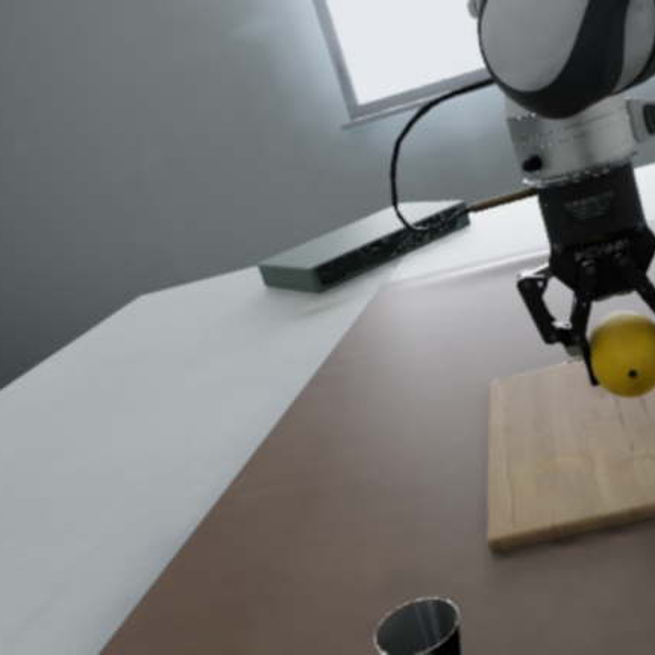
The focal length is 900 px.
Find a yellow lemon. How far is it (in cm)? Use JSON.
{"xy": [616, 351], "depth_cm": 68.7}
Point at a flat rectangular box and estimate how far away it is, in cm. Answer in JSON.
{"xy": [334, 260], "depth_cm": 173.9}
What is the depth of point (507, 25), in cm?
51.1
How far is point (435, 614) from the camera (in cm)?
48.6
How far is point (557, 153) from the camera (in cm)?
64.0
